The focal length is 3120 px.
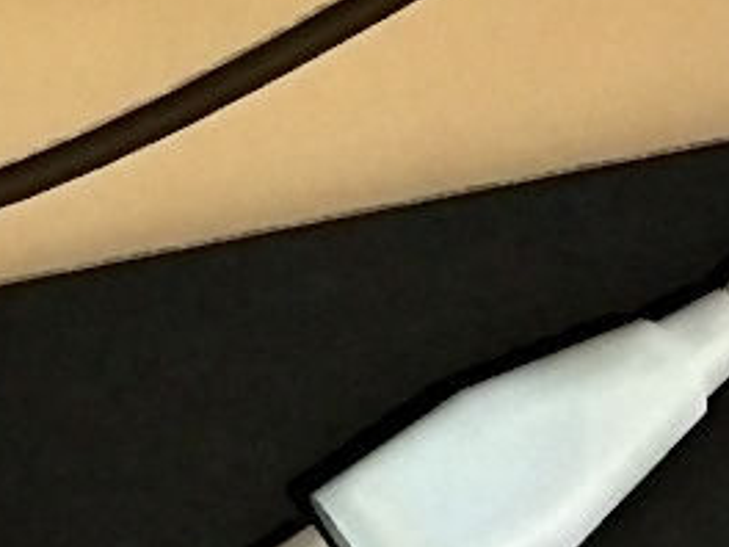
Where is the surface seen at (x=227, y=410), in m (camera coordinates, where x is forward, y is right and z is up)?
(0.328, -0.014, -0.014)

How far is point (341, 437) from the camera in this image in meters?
0.327

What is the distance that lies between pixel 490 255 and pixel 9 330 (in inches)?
2.03

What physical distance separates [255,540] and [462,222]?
4.1cm

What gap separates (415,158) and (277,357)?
0.028 metres

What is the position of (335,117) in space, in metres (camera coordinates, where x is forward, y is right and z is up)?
(0.342, -0.003, 0.017)

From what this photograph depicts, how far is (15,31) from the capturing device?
1.130ft

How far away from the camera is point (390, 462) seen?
31.8 cm

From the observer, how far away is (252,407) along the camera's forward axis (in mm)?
328

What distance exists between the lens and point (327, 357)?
0.329 metres

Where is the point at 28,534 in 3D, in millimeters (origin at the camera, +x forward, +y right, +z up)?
(324, -35, -27)

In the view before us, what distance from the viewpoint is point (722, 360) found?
32.2 centimetres

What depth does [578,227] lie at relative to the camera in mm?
334

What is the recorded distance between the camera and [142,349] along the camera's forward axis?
33.0 cm

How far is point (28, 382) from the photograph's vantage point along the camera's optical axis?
32.8 centimetres
